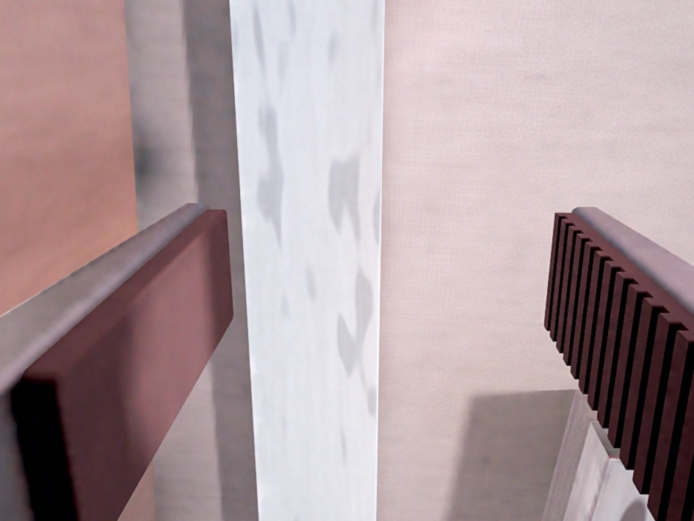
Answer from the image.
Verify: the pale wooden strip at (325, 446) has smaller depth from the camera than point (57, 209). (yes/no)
No
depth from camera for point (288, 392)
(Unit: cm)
Roughly 21.7 centimetres.
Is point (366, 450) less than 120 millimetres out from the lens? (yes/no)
No
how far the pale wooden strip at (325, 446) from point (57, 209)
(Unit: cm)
Around 11.7 centimetres.
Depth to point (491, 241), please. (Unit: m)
About 0.217 metres.
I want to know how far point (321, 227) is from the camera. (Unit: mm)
The camera is 197 millimetres from point (321, 227).
